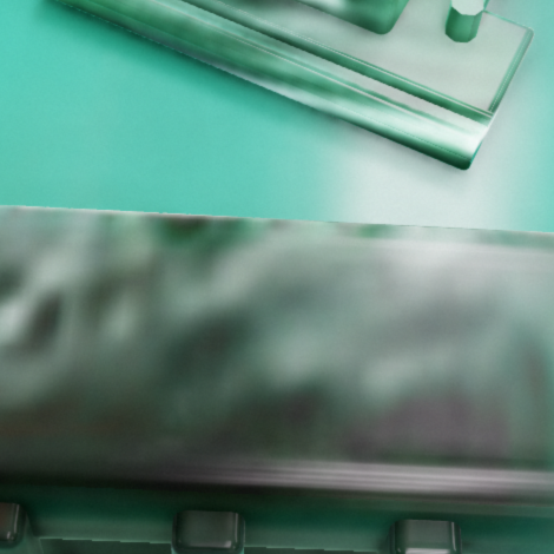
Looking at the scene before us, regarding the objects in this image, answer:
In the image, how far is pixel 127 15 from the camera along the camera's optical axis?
15.0 cm

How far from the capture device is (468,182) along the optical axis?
0.145m

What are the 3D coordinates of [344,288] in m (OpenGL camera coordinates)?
(0.003, 0.000, -0.058)

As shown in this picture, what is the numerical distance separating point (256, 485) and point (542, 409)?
1.3 centimetres

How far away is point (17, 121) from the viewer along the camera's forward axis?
146mm

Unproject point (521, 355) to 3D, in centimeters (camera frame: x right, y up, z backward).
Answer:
(1.1, -0.3, -5.7)

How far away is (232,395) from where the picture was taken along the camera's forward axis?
2.16 inches

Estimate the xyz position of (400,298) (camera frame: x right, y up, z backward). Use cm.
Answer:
(0.6, -0.1, -5.8)

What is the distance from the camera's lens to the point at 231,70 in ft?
0.489

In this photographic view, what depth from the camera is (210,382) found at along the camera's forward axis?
0.055 m

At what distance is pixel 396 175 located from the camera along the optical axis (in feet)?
0.475

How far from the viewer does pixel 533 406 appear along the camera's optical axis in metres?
0.055

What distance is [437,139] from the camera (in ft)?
0.467
